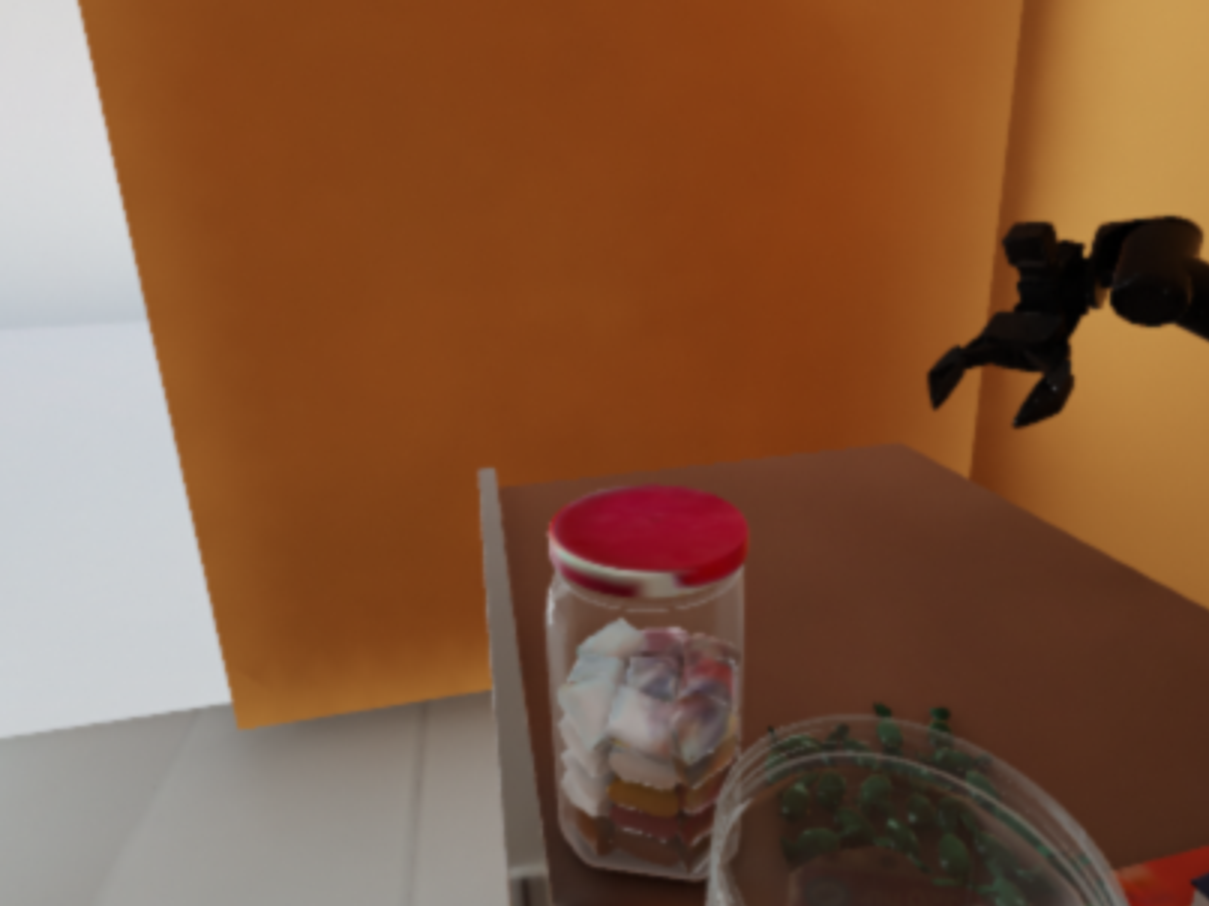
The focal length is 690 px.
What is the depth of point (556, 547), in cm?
37.3
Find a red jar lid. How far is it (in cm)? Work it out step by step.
Pixel: (631, 544)
Edge pixels: (549, 540), (746, 540)
Size in pixels = 746 − 549 = 197 px
Actual size ≈ 10.6 cm
Depth = focal length × actual size / size in pixels = 690 × 10.6 / 197 = 37.1 cm
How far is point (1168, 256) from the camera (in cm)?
78.9
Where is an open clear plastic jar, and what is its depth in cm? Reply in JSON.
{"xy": [790, 883], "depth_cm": 27.9}
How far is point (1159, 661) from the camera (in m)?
0.567
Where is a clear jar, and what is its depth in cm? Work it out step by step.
Pixel: (607, 679)
Edge pixels: (552, 723), (740, 723)
Size in pixels = 740 − 552 = 188 px
Actual size ≈ 10.5 cm
Depth = focal length × actual size / size in pixels = 690 × 10.5 / 188 = 38.5 cm
